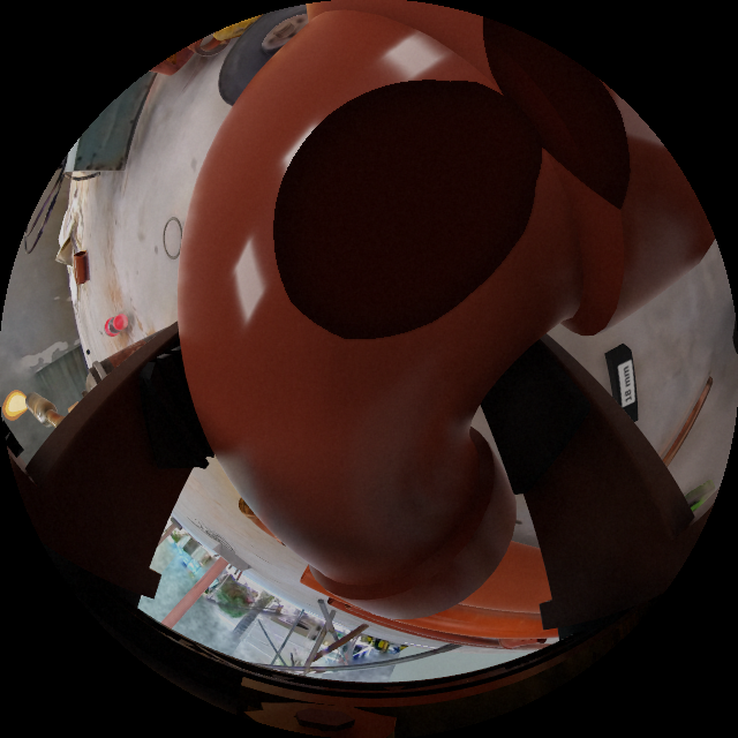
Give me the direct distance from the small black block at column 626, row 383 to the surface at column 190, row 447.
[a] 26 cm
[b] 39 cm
a

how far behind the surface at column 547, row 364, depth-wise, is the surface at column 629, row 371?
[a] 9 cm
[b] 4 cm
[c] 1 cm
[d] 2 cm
a

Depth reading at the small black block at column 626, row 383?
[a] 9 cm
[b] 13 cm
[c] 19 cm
b

